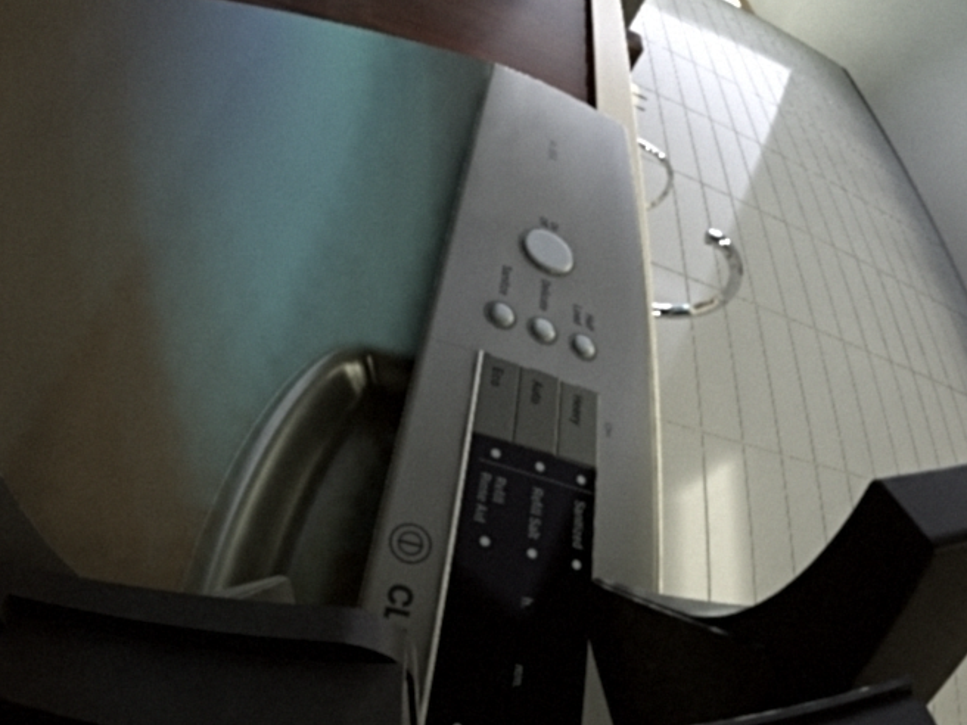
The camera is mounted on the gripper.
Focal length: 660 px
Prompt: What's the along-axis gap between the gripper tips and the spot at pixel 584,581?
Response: Roughly 1.8 centimetres.

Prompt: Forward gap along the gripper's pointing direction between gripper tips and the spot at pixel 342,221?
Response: Roughly 13.3 centimetres.

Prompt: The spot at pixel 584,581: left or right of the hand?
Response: Right.

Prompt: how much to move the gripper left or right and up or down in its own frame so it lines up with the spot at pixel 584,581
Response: Right: 4.1 centimetres, down: 1.8 centimetres.

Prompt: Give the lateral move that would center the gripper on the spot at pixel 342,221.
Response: Left: 3.7 centimetres.

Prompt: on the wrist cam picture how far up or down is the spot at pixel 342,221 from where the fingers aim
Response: Up: 5.2 centimetres.

